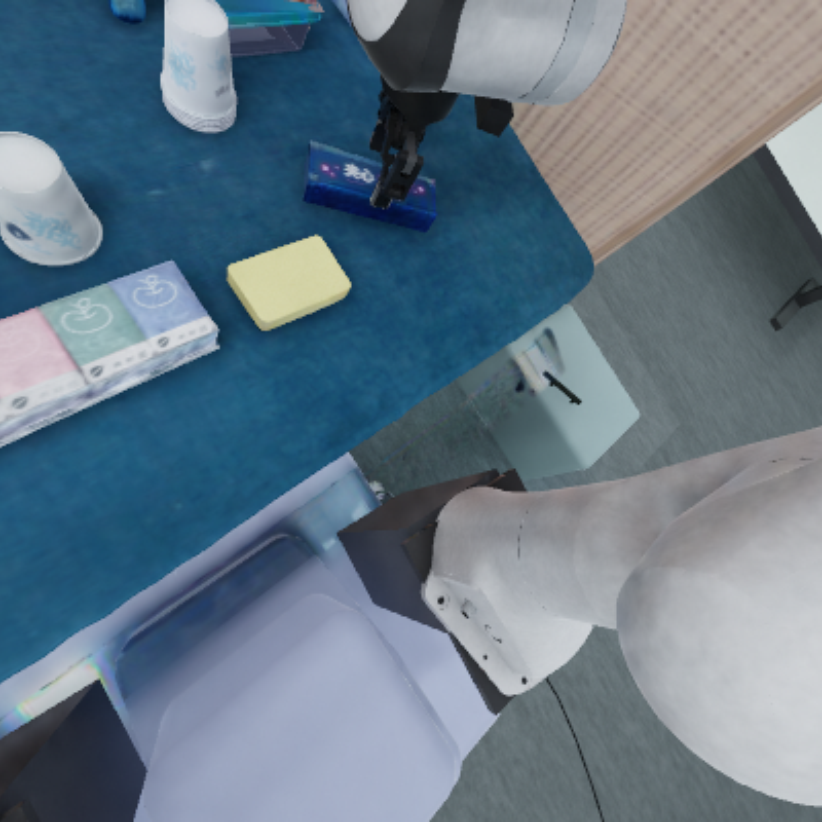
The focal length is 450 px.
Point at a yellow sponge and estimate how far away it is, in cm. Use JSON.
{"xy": [301, 270], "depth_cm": 48.7}
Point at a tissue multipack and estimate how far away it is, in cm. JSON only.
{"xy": [60, 360], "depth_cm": 36.1}
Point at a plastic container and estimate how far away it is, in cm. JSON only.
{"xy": [278, 42], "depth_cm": 55.7}
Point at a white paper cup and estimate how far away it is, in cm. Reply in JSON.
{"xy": [56, 216], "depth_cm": 37.3}
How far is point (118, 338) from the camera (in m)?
0.38
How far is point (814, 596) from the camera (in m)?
0.15
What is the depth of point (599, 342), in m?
1.82
